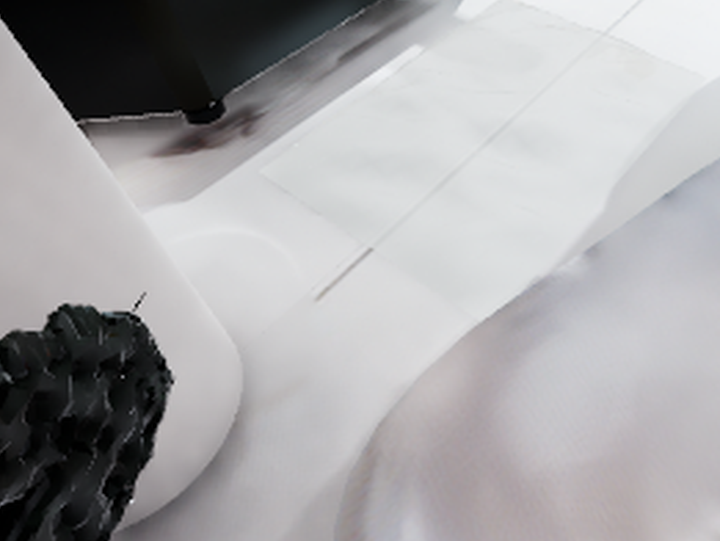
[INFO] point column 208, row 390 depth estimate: 33 cm
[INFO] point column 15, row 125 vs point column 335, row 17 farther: point column 335, row 17
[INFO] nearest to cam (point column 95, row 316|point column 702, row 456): point column 95, row 316
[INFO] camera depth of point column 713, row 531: 22 cm
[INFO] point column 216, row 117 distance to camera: 50 cm
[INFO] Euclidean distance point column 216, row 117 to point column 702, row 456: 39 cm
